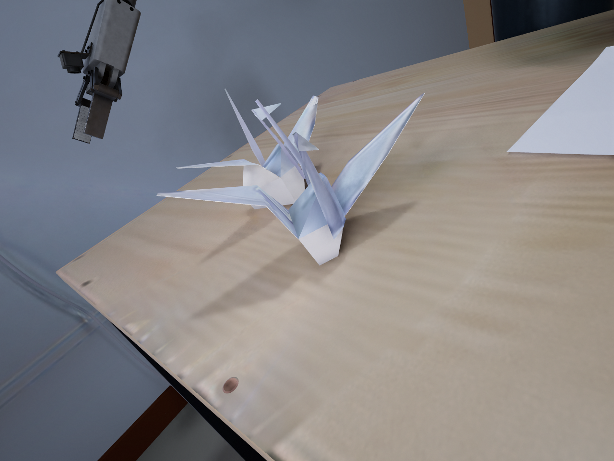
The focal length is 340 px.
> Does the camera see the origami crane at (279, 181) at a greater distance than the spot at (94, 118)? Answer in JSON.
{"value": false}
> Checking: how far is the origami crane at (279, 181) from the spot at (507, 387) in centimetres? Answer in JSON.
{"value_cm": 21.7}
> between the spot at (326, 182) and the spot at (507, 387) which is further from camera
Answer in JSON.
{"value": "spot at (326, 182)"}
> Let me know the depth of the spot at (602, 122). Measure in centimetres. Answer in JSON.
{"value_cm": 21.6}
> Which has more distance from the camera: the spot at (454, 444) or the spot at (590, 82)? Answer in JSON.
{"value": "spot at (590, 82)"}
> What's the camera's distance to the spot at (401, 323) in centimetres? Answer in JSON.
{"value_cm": 15.0}
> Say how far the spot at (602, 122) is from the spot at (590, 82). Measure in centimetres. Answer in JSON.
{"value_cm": 8.1}
